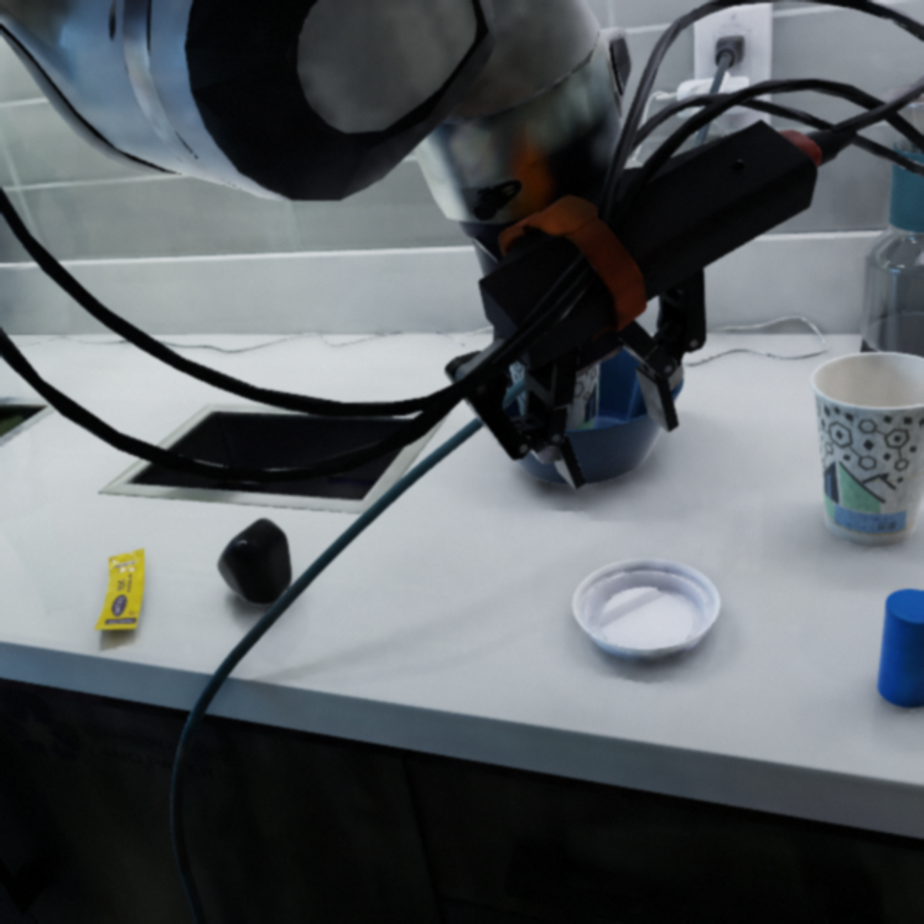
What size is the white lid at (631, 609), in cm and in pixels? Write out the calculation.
Actual size ≈ 9.2 cm
Edge pixels: (573, 609), (718, 609)
Size in the image = 718 - 573 = 145 px
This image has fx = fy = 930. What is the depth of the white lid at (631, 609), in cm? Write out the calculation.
Distance = focal length · actual size / size in the image = 930 · 9.2 / 145 = 59.0 cm
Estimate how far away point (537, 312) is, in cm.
32.9
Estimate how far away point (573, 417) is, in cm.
77.8
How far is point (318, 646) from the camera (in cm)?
63.4
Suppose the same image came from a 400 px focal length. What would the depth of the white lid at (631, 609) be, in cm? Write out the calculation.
Distance = focal length · actual size / size in the image = 400 · 9.2 / 145 = 25.4 cm
